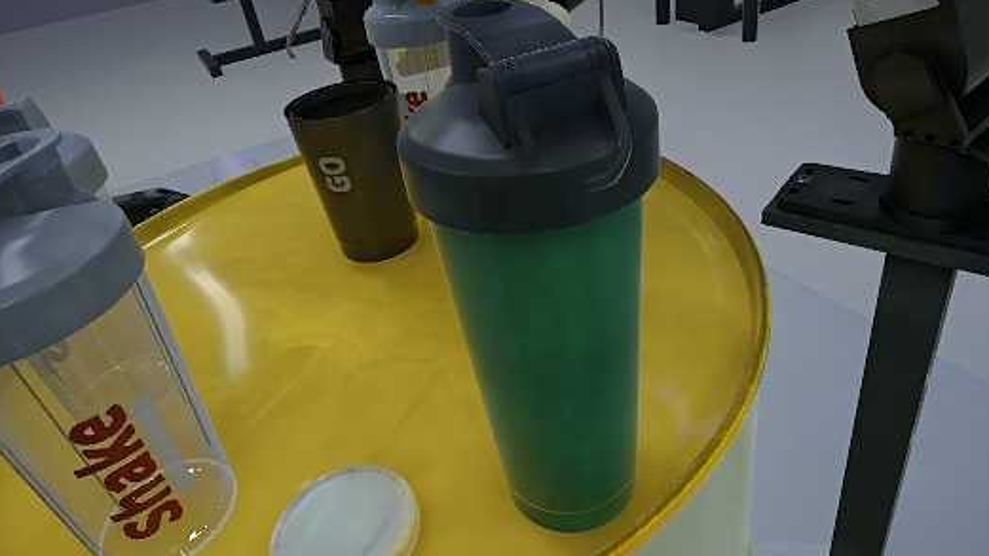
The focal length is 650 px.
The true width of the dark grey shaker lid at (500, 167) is 0.085m.
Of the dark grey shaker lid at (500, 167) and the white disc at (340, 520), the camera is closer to the dark grey shaker lid.
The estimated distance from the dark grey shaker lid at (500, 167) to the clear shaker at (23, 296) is 0.179m.
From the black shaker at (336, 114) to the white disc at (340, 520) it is 0.334m.
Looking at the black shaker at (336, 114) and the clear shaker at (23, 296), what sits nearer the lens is the clear shaker.
